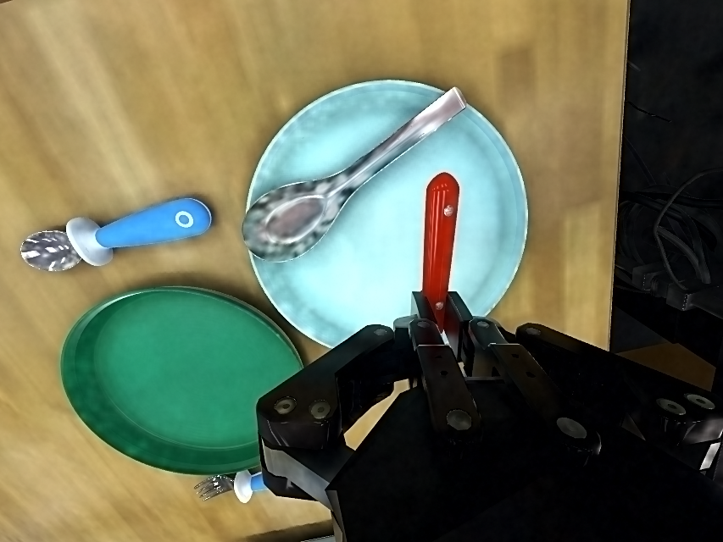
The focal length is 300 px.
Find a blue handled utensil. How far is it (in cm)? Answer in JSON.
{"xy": [102, 240], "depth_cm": 19.5}
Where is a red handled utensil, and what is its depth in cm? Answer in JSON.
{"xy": [447, 203], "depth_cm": 14.1}
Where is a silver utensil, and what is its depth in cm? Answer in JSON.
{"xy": [290, 206], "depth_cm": 20.1}
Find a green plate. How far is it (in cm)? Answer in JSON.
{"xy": [194, 417], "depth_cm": 27.2}
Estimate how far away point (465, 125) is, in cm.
19.0
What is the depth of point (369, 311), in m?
0.241
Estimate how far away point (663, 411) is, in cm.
8.0
